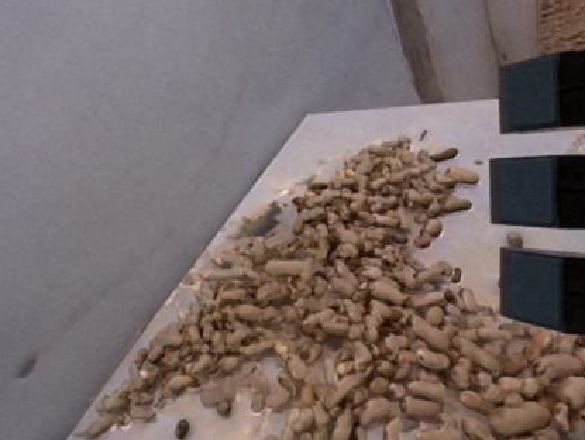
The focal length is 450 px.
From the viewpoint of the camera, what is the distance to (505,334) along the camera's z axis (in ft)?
1.494

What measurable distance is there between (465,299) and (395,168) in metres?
0.223

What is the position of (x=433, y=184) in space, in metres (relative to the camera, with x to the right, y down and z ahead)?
(0.170, -0.049, 0.613)

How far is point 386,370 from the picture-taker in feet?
1.464

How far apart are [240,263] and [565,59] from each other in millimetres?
480

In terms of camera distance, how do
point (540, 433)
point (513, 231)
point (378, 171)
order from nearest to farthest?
point (540, 433) → point (513, 231) → point (378, 171)

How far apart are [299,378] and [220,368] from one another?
0.101 m

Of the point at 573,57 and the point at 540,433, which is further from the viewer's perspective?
the point at 540,433

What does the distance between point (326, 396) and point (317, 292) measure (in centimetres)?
10.7

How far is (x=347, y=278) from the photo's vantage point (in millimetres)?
517

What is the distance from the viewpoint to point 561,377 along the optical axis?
422 mm

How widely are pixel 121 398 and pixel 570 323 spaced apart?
50.6cm

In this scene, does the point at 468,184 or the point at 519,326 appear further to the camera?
the point at 468,184

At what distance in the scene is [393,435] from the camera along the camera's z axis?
423mm

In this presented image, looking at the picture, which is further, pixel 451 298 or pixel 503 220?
pixel 451 298

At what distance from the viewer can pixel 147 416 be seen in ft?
1.649

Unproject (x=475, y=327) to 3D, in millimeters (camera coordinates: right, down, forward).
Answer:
(159, 95, 466)

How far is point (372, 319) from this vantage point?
1.565 feet

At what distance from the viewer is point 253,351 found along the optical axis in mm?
516

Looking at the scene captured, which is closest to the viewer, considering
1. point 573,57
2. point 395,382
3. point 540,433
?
point 573,57

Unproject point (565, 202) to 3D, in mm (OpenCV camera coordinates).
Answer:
(85, -7, 167)

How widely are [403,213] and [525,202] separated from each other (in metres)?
0.424

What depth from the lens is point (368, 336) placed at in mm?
467
